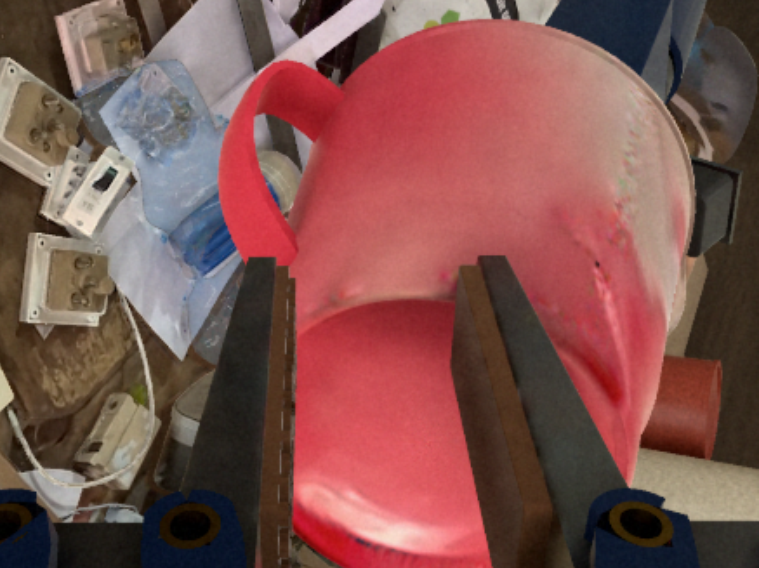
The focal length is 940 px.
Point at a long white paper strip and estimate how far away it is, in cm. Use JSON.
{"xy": [353, 13], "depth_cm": 87.9}
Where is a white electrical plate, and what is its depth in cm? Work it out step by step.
Position in the image: (61, 284)
Edges: (24, 268), (109, 277)
Apparent size = √((109 - 24)² + (277 - 268)²) = 85 px
Real size ≈ 6.7 cm
Distance from the camera = focal length · real size / apparent size = 940 · 6.7 / 85 = 74.1 cm
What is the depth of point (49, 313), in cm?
70.0
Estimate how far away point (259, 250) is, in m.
0.186
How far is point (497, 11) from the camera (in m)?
1.094
